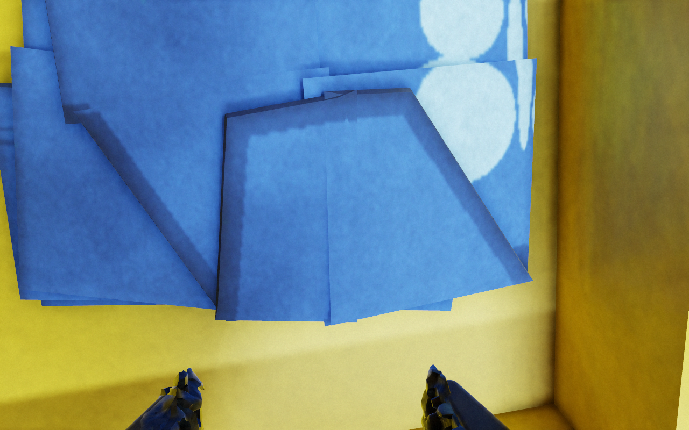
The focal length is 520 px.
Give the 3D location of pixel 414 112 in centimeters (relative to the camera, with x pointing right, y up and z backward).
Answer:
(2.2, 3.2, -16.3)

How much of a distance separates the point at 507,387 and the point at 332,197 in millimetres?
146

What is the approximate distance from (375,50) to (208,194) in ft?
0.233

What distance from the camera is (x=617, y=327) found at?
18.9 centimetres

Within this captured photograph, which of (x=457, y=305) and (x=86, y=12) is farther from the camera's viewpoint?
(x=457, y=305)

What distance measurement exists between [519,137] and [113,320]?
6.90 inches

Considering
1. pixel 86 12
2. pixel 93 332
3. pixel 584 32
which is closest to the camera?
pixel 86 12

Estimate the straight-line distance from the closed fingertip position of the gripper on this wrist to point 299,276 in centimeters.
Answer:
8.0

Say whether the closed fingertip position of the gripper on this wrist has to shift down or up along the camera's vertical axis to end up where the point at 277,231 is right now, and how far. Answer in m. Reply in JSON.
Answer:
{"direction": "up", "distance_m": 0.032}

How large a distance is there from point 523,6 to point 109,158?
0.149 meters

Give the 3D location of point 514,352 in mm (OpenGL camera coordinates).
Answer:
(79, -64, -240)

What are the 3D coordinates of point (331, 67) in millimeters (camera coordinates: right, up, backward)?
(-4, 46, -162)

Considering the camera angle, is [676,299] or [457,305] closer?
[676,299]

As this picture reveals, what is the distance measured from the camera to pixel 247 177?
0.161 meters

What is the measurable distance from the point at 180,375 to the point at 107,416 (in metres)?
0.170

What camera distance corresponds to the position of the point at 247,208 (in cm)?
16.4

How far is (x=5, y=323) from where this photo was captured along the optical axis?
8.15 inches

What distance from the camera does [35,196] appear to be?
17.3cm

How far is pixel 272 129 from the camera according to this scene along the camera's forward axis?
15.6 cm

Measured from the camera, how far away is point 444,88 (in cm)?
17.0

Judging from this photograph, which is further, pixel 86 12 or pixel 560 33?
pixel 560 33

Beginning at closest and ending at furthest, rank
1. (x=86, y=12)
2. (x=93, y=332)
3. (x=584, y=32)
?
(x=86, y=12) → (x=584, y=32) → (x=93, y=332)

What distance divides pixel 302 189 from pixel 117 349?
0.118 meters

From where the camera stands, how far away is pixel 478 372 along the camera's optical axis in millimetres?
241

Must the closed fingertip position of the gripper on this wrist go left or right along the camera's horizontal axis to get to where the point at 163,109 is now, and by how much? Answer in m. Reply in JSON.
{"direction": "left", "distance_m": 0.051}

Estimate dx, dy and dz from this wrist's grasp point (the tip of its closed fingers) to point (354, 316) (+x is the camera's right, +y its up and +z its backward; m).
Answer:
(0.008, 0.002, -0.083)

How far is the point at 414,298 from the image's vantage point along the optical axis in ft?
0.600
